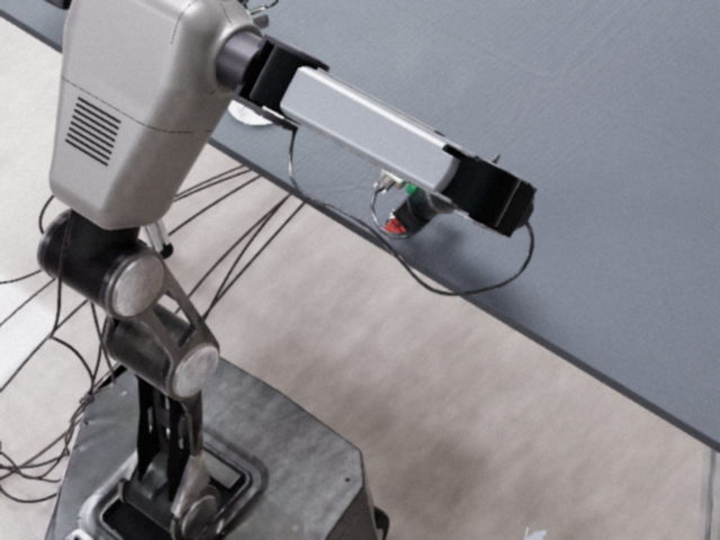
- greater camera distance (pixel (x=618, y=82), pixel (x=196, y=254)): Pixel (x=196, y=254).
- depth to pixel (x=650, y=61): 291 centimeters.
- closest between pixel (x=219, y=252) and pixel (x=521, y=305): Pixel (x=521, y=305).
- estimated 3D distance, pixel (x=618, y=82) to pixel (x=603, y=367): 60 centimeters.
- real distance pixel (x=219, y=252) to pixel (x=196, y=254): 6 centimeters.
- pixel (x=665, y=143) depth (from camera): 279 centimeters.
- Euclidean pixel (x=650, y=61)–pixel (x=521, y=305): 57 centimeters.
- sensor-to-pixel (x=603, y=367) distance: 255 centimeters.
